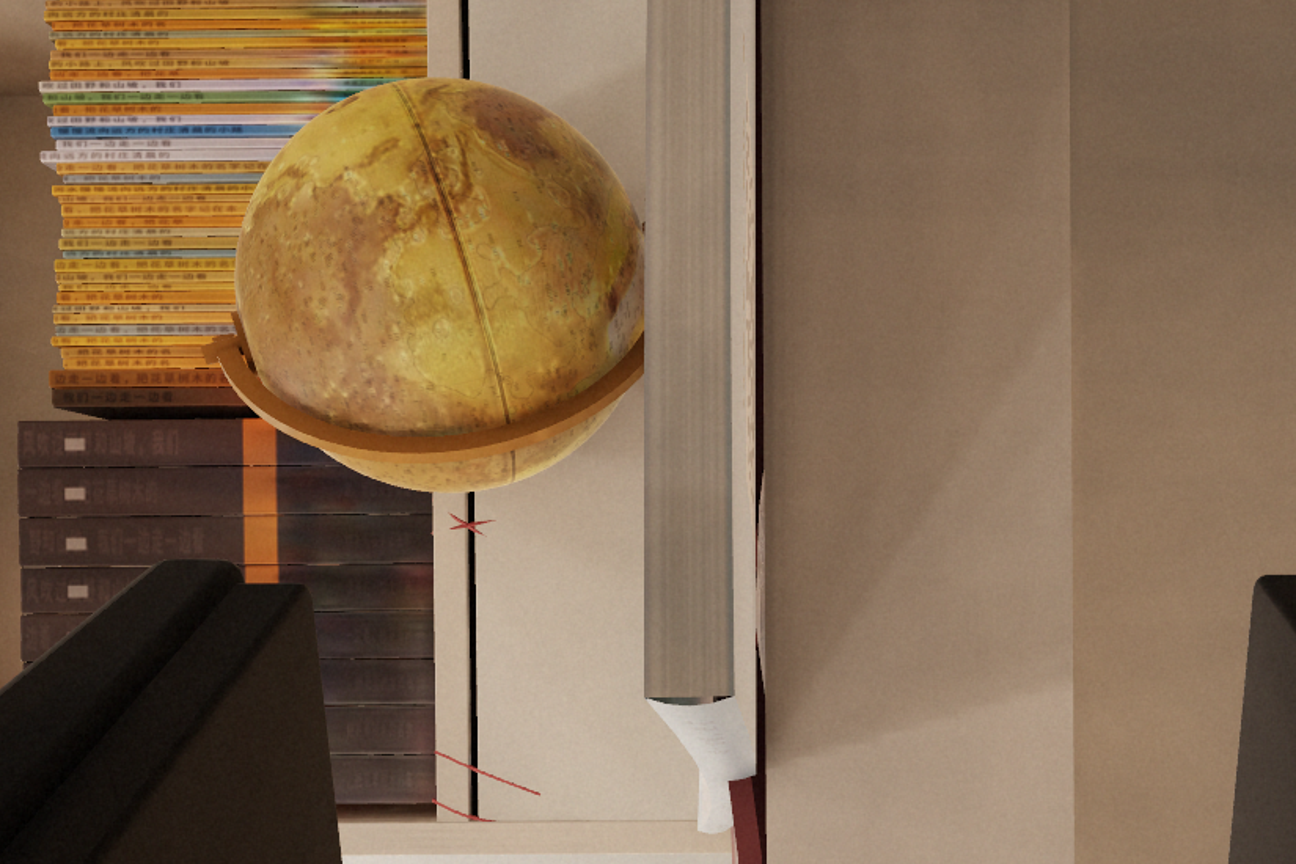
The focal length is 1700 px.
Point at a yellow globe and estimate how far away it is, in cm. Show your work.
Location: (424, 291)
Endpoints: (254, 191), (635, 381)
Size in the image = √((635 - 254)² + (381 - 191)²) = 426 px
Physical size ≈ 19.9 cm
Depth = focal length · physical size / size in the image = 1700 · 19.9 / 426 = 79.4 cm
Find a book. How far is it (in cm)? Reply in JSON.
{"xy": [718, 264], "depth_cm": 9.8}
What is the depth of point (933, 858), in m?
0.15
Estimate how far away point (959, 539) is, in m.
0.15
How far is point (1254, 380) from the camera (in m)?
0.21
